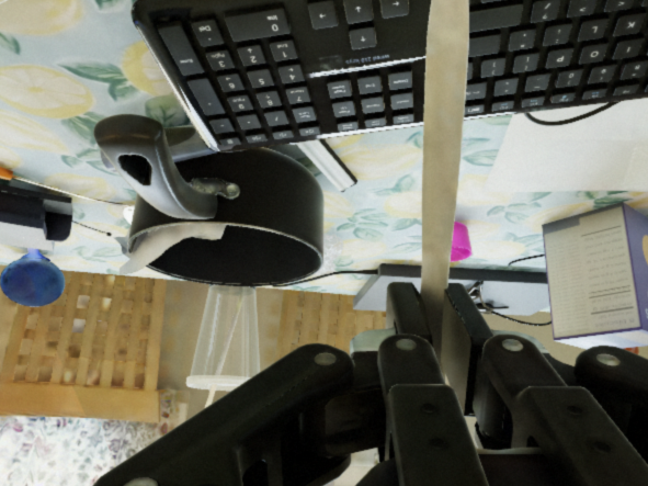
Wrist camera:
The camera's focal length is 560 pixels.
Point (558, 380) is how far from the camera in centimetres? Roughly 11.0 cm.
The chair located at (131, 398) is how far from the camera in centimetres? Roughly 152.0 cm.
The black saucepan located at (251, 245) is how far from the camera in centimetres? Roughly 64.3 cm.
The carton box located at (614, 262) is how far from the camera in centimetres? Roughly 59.1 cm.
